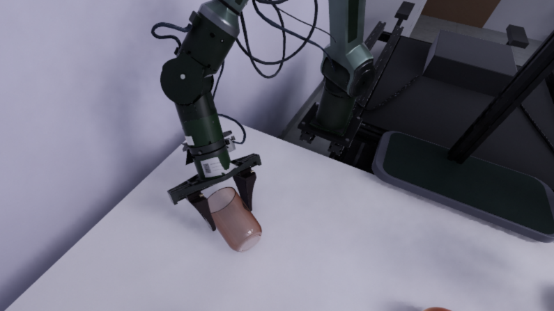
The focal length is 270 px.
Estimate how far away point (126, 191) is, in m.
0.65
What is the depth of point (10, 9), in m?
0.33
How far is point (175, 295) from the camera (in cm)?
40.8
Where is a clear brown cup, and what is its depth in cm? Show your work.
Pixel: (231, 218)
Endpoints: (213, 192), (252, 247)
Span in the image = √((252 − 213)² + (247 − 192)²) = 67 px
Actual span ≈ 11.5 cm
Distance from the camera = focal length × actual span ÷ span in the image = 270 × 11.5 ÷ 67 = 46.3 cm
